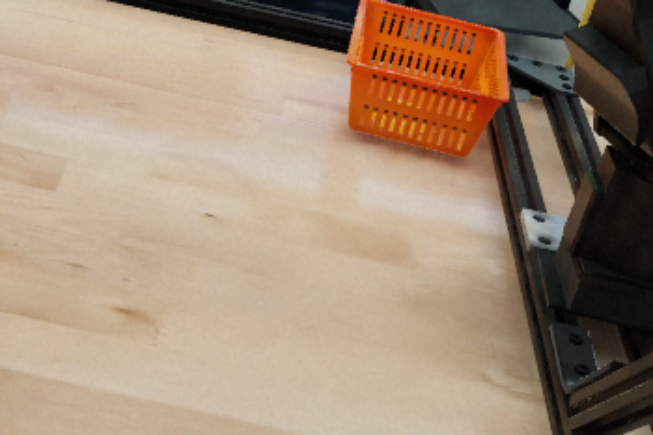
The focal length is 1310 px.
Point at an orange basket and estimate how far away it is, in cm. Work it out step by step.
Position in the image: (444, 111)
Opposite edges: (347, 60), (509, 100)
Size in pixels = sqrt((509 - 347)^2 + (100 - 60)^2) = 167 px
Actual size: about 11.3 cm
Distance = focal length * actual size / size in pixels = 1310 * 11.3 / 167 = 88.6 cm
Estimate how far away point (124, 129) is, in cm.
86.9
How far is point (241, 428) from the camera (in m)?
0.614
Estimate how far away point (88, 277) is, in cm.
70.2
